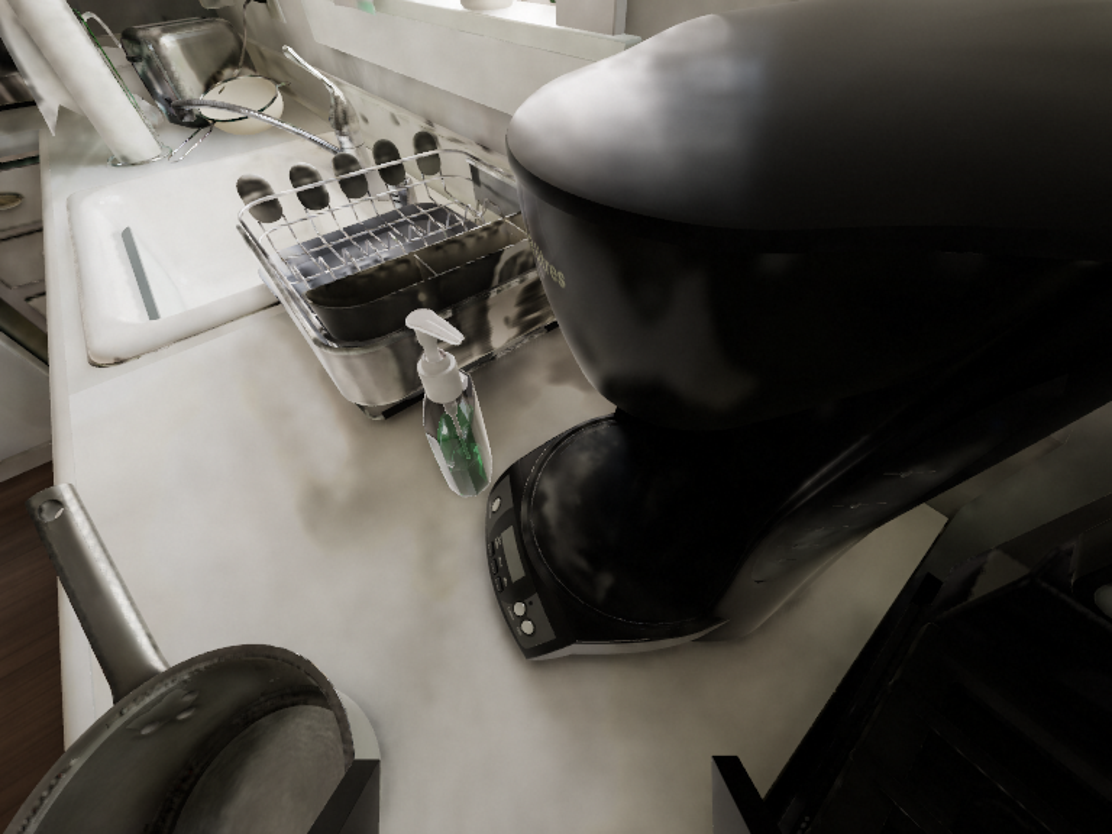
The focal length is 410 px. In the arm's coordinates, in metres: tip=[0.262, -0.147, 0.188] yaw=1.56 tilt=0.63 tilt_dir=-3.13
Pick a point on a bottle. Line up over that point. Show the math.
Bottle: at (443, 422)
Going straight down, the gripper lands at: (557, 753)
Offset right in the image: about -0.082 m
Offset up in the image: about 0.189 m
Image right, in the arm's axes = (cos(yaw), sin(yaw)) = (cos(1.56), sin(1.56)) = (0.011, 1.000)
Image up, in the arm's axes = (-sin(yaw), cos(yaw)) = (-1.000, 0.011)
Move = offset right * image right + offset up * image up = -0.082 * (0.011, 1.000) + 0.189 * (-1.000, 0.011) = (-0.190, -0.080) m
Target = tip + move = (0.262, -0.147) + (-0.190, -0.080) = (0.072, -0.227) m
Length of the move = sqrt((-0.190)^2 + (-0.080)^2) = 0.206 m
Already lined up (within 0.02 m)? 0.206 >= 0.02, so no
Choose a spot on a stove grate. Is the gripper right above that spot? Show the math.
Stove grate: at (883, 740)
Going straight down, the gripper lands at: (557, 753)
Offset right in the image: about 0.191 m
Offset up in the image: about 0.006 m
Image right, in the arm's axes = (cos(yaw), sin(yaw)) = (cos(1.56), sin(1.56)) = (0.011, 1.000)
Image up, in the arm's axes = (-sin(yaw), cos(yaw)) = (-1.000, 0.011)
Move = offset right * image right + offset up * image up = 0.191 * (0.011, 1.000) + 0.006 * (-1.000, 0.011) = (-0.004, 0.191) m
Target = tip + move = (0.262, -0.147) + (-0.004, 0.191) = (0.258, 0.044) m
Length of the move = sqrt((-0.004)^2 + 0.191^2) = 0.191 m
Lined up (within 0.02 m)? 0.191 >= 0.02, so no
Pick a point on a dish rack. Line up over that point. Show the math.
Dish rack: at (390, 372)
Going straight down, the gripper lands at: (557, 753)
Offset right in the image: about -0.144 m
Offset up in the image: about 0.255 m
Image right, in the arm's axes = (cos(yaw), sin(yaw)) = (cos(1.56), sin(1.56)) = (0.011, 1.000)
Image up, in the arm's axes = (-sin(yaw), cos(yaw)) = (-1.000, 0.011)
Move = offset right * image right + offset up * image up = -0.144 * (0.011, 1.000) + 0.255 * (-1.000, 0.011) = (-0.257, -0.141) m
Target = tip + move = (0.262, -0.147) + (-0.257, -0.141) = (0.005, -0.288) m
Length of the move = sqrt((-0.257)^2 + (-0.141)^2) = 0.293 m
Already lined up (within 0.02 m)? 0.293 >= 0.02, so no
